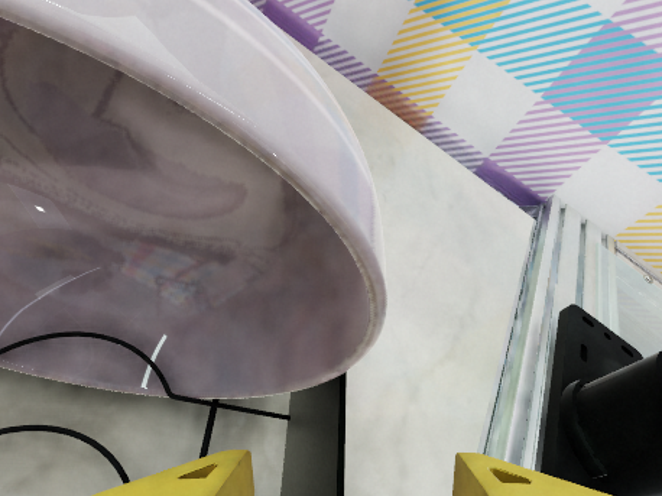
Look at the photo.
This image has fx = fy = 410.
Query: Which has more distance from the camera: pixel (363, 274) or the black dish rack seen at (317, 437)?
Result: the black dish rack seen at (317, 437)
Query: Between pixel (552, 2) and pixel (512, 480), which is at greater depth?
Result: pixel (552, 2)
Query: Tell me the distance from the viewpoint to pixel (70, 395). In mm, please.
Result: about 169mm
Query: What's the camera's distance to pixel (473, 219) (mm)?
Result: about 373mm
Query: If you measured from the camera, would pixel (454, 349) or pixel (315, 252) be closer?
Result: pixel (315, 252)
